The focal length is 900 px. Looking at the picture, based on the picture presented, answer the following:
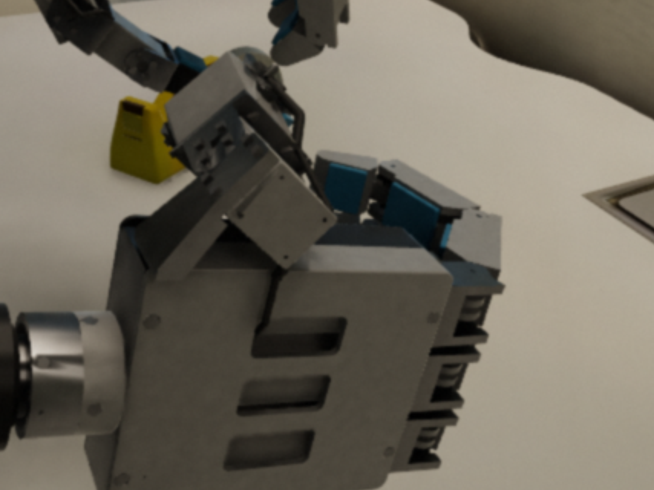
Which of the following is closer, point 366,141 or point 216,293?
point 216,293

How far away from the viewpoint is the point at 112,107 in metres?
0.948

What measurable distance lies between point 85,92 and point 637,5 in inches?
24.01

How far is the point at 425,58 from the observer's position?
43.17 inches

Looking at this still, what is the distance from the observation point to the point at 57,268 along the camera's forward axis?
697mm

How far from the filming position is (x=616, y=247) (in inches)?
29.23

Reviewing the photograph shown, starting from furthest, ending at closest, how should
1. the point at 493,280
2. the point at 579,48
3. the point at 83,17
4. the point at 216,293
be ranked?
1. the point at 579,48
2. the point at 83,17
3. the point at 493,280
4. the point at 216,293

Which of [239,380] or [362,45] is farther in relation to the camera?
[362,45]

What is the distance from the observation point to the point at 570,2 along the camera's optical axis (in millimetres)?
1078

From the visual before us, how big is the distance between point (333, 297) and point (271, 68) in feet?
0.294

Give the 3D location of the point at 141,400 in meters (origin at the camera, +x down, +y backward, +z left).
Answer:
(0.050, -0.294, 0.060)

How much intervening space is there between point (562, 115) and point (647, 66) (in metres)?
0.120

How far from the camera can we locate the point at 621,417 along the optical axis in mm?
569

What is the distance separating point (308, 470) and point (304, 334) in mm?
53

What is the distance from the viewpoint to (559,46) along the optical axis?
1.112 m

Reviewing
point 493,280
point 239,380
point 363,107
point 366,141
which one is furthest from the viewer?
point 363,107

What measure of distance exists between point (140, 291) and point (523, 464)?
1.081ft

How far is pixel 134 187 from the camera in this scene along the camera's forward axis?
807 mm

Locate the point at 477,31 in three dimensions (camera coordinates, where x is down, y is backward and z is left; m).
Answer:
(-0.299, -1.257, -0.210)

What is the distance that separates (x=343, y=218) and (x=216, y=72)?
14.1 centimetres

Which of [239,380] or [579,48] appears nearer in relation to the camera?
[239,380]

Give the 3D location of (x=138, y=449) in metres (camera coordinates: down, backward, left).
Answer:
(0.068, -0.303, 0.063)

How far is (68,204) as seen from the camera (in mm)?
779
